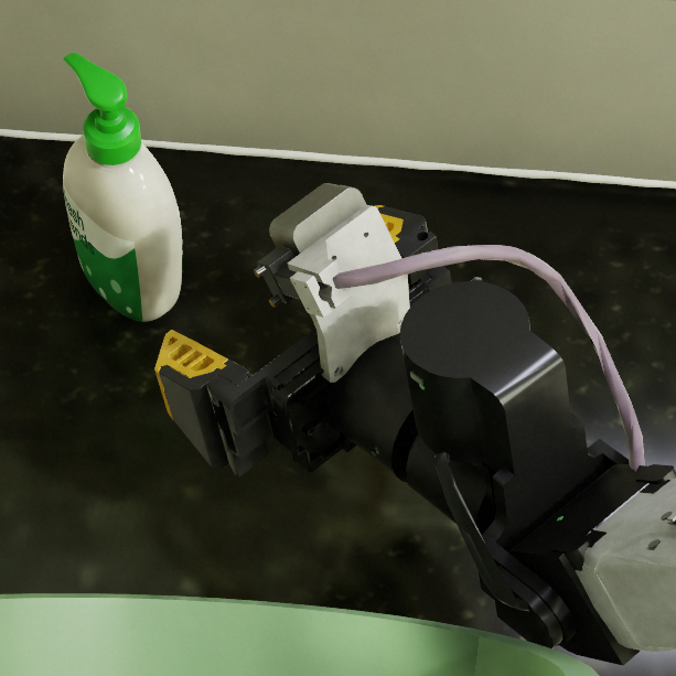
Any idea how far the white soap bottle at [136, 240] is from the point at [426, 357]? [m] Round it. 0.3 m
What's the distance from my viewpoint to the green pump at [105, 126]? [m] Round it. 1.2 m
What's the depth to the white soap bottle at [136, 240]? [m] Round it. 1.2 m
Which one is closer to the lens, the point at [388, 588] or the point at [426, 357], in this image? The point at [426, 357]
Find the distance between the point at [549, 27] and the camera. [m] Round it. 1.3 m
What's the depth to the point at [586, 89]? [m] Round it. 1.3 m
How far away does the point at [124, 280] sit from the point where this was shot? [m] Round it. 1.3 m
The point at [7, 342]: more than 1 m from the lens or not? Yes
